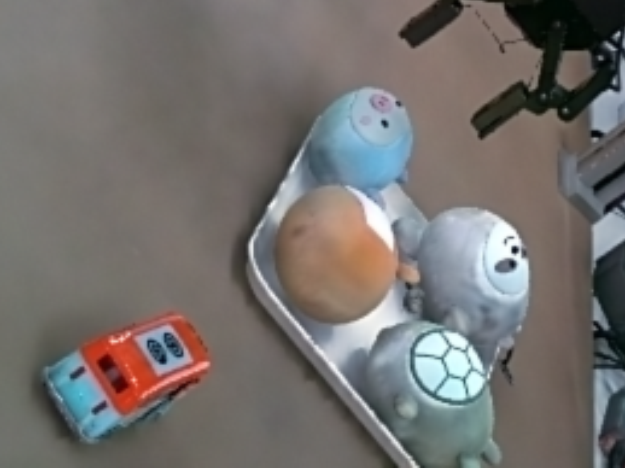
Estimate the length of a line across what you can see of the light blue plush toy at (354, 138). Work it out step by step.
Real size ≈ 7.5 cm
Edge pixels: (316, 123), (407, 159)
Size in pixels = √((407 − 316)² + (159 − 123)²) = 98 px
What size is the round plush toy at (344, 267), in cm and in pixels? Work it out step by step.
Real size ≈ 9.2 cm
Edge pixels: (299, 198), (372, 310)
Size in pixels = √((372 − 299)² + (310 − 198)²) = 134 px
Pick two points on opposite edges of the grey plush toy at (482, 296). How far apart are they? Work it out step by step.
Real size ≈ 9.6 cm
Edge pixels: (403, 308), (528, 290)
Size in pixels = √((528 − 403)² + (308 − 290)²) = 126 px
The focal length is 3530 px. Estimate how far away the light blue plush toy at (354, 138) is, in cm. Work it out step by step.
Distance from the camera = focal length × real size ÷ size in pixels = 3530 × 7.5 ÷ 98 = 270.2 cm
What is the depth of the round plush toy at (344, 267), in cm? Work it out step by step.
Distance from the camera = focal length × real size ÷ size in pixels = 3530 × 9.2 ÷ 134 = 242.4 cm
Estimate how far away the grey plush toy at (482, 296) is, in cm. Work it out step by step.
Distance from the camera = focal length × real size ÷ size in pixels = 3530 × 9.6 ÷ 126 = 269.0 cm
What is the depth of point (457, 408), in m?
2.409
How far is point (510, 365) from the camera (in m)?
2.698
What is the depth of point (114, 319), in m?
2.210
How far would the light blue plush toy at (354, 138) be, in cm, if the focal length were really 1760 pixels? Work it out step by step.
Distance from the camera = focal length × real size ÷ size in pixels = 1760 × 7.5 ÷ 98 = 134.7 cm
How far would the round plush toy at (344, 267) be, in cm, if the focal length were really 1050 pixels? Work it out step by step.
Distance from the camera = focal length × real size ÷ size in pixels = 1050 × 9.2 ÷ 134 = 72.1 cm
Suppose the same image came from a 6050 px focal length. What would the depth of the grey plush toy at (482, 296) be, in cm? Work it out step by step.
Distance from the camera = focal length × real size ÷ size in pixels = 6050 × 9.6 ÷ 126 = 461.0 cm
